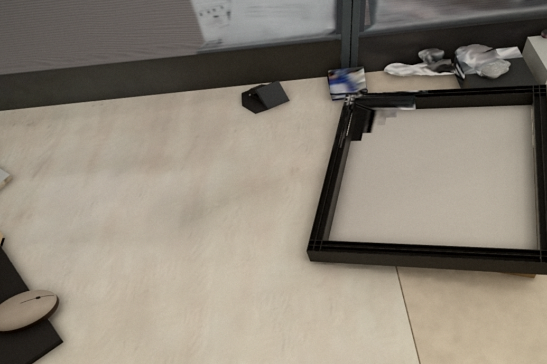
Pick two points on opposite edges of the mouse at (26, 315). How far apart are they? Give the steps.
True size ≈ 6.3 cm
Endpoints: (16, 295), (32, 327)
Size in the image = √((32 - 16)² + (327 - 295)²) = 36 px
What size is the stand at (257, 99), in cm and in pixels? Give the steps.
True size ≈ 10.1 cm
Endpoints: (242, 106), (283, 89)
Size in the image = √((283 - 242)² + (106 - 89)²) = 44 px
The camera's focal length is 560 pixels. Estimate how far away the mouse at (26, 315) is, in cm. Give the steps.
Distance from the camera = focal length × true size / size in the image = 560 × 6.3 / 36 = 98.0 cm
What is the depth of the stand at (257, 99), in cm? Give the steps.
Distance from the camera = focal length × true size / size in the image = 560 × 10.1 / 44 = 128.5 cm
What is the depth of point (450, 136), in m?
1.110
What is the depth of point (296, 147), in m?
1.185
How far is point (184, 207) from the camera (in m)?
1.105
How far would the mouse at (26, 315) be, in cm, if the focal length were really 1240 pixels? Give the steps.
Distance from the camera = focal length × true size / size in the image = 1240 × 6.3 / 36 = 217.0 cm
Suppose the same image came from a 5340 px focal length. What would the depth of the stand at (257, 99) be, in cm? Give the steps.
Distance from the camera = focal length × true size / size in the image = 5340 × 10.1 / 44 = 1225.8 cm
